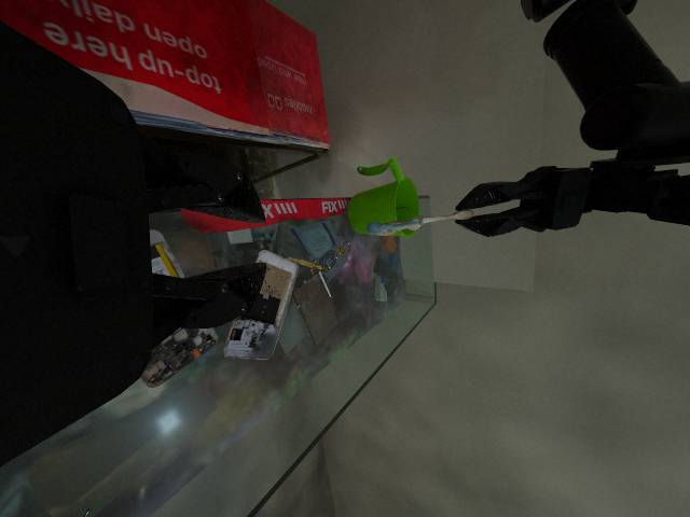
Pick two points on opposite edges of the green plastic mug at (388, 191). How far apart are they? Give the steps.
True size ≈ 14.1 cm
Edge pixels: (348, 205), (413, 183)
Size in the image = √((413 - 348)² + (205 - 183)²) = 69 px
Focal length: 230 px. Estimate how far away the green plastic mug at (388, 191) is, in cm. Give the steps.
Depth = focal length · true size / size in the image = 230 · 14.1 / 69 = 47.0 cm
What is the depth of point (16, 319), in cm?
4.2
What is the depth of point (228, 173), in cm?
12.8
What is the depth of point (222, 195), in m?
0.121
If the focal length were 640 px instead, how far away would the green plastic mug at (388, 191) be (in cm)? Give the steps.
Depth = focal length · true size / size in the image = 640 · 14.1 / 69 = 130.8 cm
